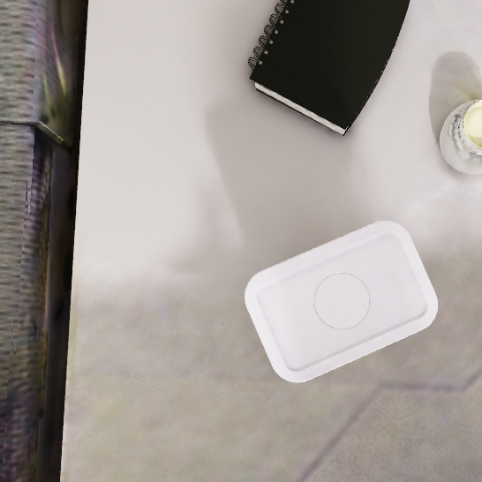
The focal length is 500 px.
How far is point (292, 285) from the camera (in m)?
0.441
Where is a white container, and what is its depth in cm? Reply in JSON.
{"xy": [328, 289], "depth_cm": 44.3}
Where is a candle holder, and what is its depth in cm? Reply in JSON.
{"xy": [472, 146], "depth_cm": 55.4}
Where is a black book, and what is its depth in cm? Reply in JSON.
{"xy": [314, 59], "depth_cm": 59.0}
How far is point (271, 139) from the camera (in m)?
0.607
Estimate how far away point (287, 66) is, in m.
0.588
